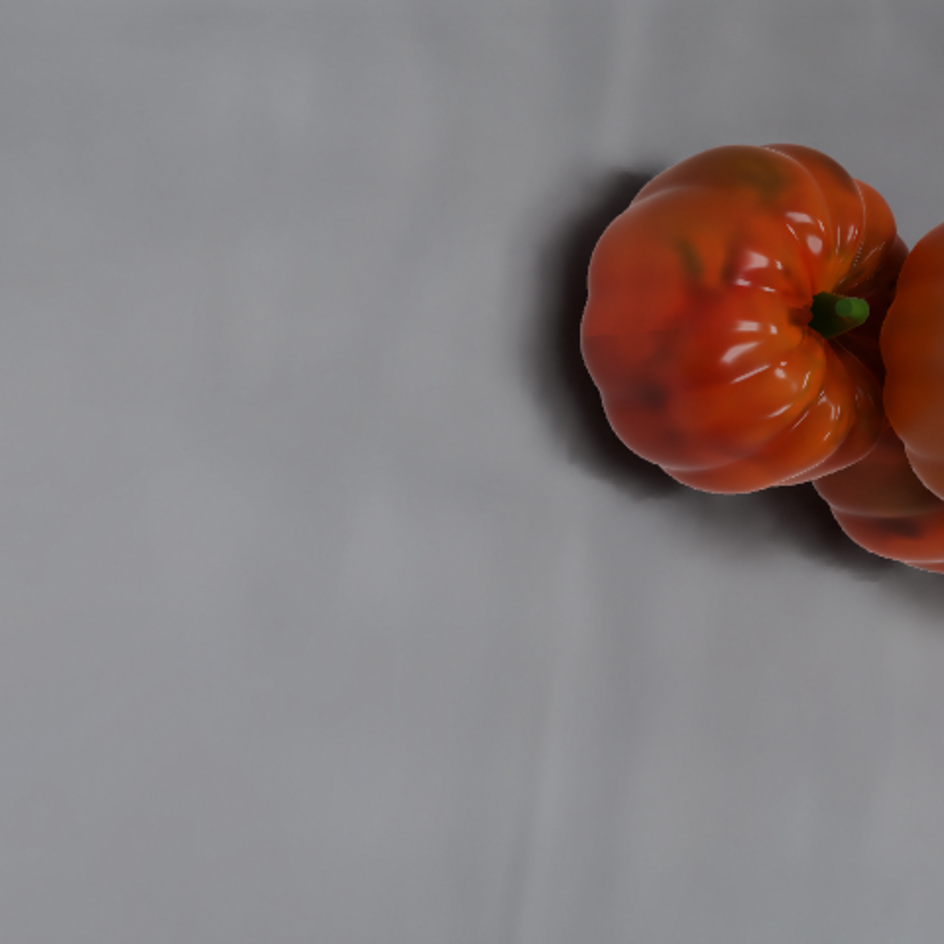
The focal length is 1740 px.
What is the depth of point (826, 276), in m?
0.417
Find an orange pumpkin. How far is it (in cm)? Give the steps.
Position in the image: (781, 262)
Edge pixels: (722, 493), (761, 145)
Apparent size = sqrt((761 - 722)^2 + (493 - 145)^2) = 350 px
True size: about 8.5 cm
Depth = focal length * true size / apparent size = 1740 * 8.5 / 350 = 42.3 cm
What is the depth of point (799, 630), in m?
0.497
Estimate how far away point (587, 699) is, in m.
0.454
